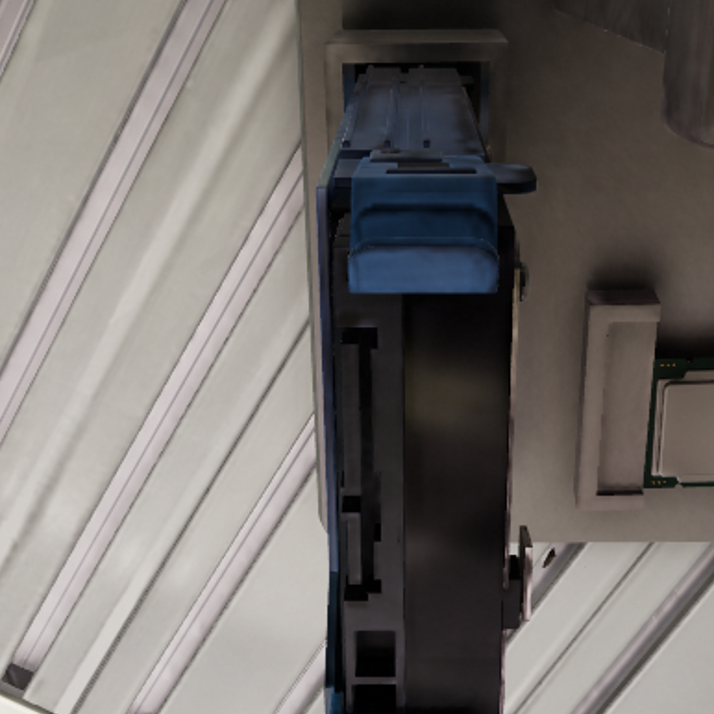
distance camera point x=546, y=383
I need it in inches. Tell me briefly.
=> The camera is separated from point x=546, y=383 by 11.4in.
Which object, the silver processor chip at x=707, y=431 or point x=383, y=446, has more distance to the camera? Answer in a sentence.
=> In this photo, of the silver processor chip at x=707, y=431 and point x=383, y=446, the more distant one is the silver processor chip at x=707, y=431.
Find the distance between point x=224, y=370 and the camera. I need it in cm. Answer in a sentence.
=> From where the picture was taken, point x=224, y=370 is about 30.1cm away.
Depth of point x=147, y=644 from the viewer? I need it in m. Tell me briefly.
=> The camera is separated from point x=147, y=644 by 0.334m.
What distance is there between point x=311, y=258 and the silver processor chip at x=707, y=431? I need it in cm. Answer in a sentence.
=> The vector from point x=311, y=258 to the silver processor chip at x=707, y=431 has a length of 11.2cm.
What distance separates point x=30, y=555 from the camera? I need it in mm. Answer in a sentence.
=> Seen from the camera, point x=30, y=555 lies at a depth of 325mm.
